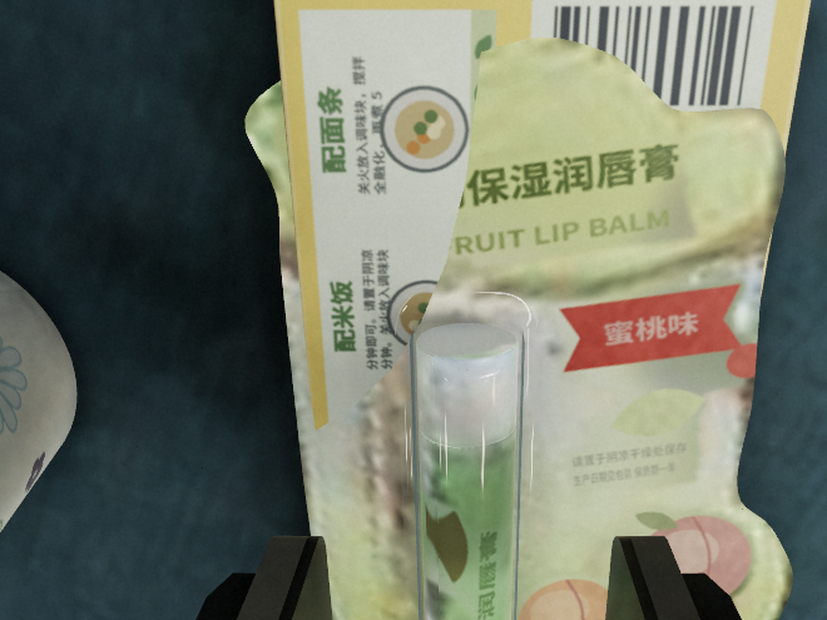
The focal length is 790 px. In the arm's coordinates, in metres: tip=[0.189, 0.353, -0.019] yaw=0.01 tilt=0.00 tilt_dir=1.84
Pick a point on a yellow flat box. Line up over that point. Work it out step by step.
Yellow flat box: pixel (370, 24)
Going straight down, the gripper lands at: (469, 540)
Offset right in the picture ≈ -0.014 m
Offset up in the picture ≈ 0.076 m
Picture right, in the arm's axes = (cos(yaw), sin(yaw)) = (cos(0.01), sin(0.01)) = (1.000, 0.010)
Picture up, in the arm's axes = (-sin(yaw), cos(yaw)) = (-0.010, 1.000)
Move = offset right · picture right + offset up · picture up = -0.014 · (1.000, 0.010) + 0.076 · (-0.010, 1.000) = (-0.015, 0.076) m
New position = tip + move = (0.189, 0.353) + (-0.015, 0.076) = (0.174, 0.429) m
Distance to move = √((-0.015)² + 0.076²) = 0.077 m
Already lined up (within 0.02 m)? 0.077 ≥ 0.02, so no
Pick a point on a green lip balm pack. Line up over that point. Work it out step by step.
Green lip balm pack: pixel (544, 291)
Going straight down, the gripper lands at: (469, 540)
Offset right in the picture ≈ 0.012 m
Offset up in the picture ≈ 0.037 m
Picture right, in the arm's axes = (cos(yaw), sin(yaw)) = (cos(0.01), sin(0.01)) = (1.000, 0.010)
Picture up, in the arm's axes = (-sin(yaw), cos(yaw)) = (-0.010, 1.000)
Move = offset right · picture right + offset up · picture up = 0.012 · (1.000, 0.010) + 0.037 · (-0.010, 1.000) = (0.012, 0.037) m
New position = tip + move = (0.189, 0.353) + (0.012, 0.037) = (0.201, 0.390) m
Distance to move = √(0.012² + 0.037²) = 0.039 m
Already lined up (within 0.02 m)? 0.039 ≥ 0.02, so no
